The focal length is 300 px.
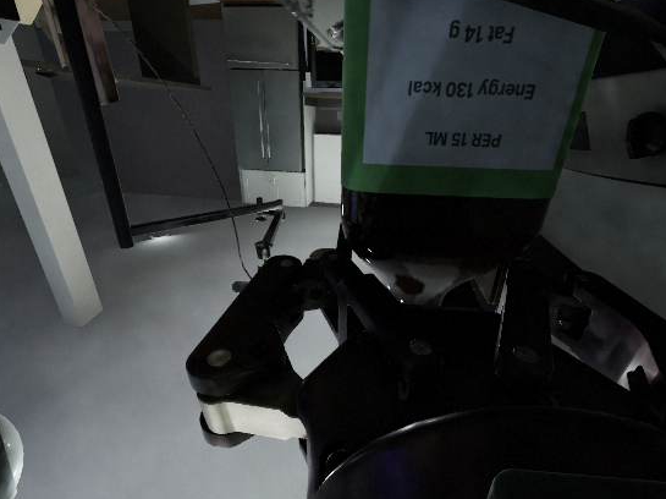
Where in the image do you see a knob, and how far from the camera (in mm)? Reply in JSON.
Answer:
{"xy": [658, 129], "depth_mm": 345}

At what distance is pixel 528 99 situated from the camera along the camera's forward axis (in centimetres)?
7.9

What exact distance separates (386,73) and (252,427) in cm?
9.9

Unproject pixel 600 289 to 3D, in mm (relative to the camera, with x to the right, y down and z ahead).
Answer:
(96, 14, 103)

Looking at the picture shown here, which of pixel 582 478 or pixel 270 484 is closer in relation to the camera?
pixel 582 478

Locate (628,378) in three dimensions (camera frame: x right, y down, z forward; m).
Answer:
(0.082, 0.035, 0.080)

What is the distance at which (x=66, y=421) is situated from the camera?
1.487 metres

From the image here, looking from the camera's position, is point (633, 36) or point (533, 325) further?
point (533, 325)

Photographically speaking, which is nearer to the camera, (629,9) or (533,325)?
(629,9)

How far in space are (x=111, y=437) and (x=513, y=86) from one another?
188.1 centimetres

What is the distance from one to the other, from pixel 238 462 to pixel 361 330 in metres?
1.526

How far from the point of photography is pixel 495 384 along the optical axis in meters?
0.073

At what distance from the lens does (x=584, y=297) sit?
104mm

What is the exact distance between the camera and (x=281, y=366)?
81 millimetres

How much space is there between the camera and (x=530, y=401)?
0.069 meters

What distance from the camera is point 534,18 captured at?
0.071 metres

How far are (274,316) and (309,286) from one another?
2.4 centimetres

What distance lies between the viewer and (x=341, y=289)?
0.336 feet
